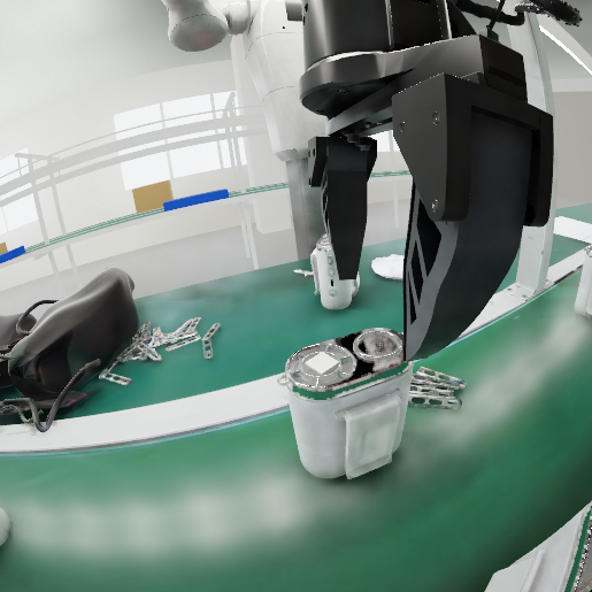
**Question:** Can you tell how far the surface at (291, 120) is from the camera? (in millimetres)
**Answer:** around 479 mm

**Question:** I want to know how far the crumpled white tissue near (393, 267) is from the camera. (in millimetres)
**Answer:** around 430 mm

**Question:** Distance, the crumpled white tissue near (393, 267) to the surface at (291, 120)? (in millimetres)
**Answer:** around 323 mm

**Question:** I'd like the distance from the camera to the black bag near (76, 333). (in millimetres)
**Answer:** around 249 mm

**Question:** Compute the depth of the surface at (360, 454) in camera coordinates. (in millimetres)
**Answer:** around 139 mm

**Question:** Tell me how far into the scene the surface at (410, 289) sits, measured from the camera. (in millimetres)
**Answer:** around 89 mm

